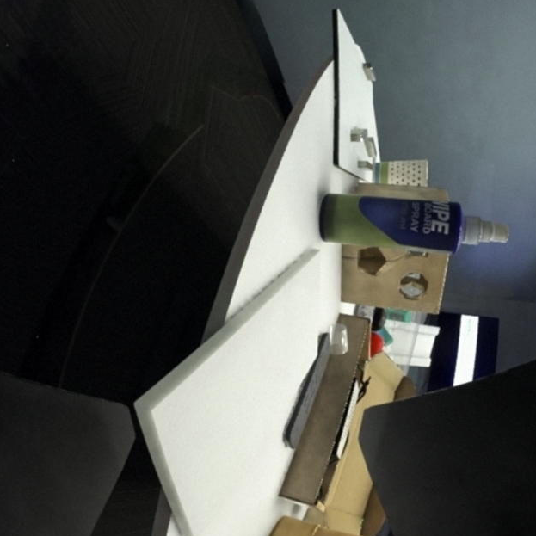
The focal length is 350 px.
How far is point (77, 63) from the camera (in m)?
0.795
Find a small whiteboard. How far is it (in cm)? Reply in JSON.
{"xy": [360, 112], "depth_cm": 48.3}
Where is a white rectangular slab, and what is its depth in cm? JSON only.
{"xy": [202, 403], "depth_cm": 15.4}
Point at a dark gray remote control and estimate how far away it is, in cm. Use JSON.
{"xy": [318, 363], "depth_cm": 36.8}
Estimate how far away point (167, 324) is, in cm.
130.7
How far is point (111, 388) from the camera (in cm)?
107.0
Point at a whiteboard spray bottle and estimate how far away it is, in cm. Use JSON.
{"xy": [348, 226], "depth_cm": 31.9}
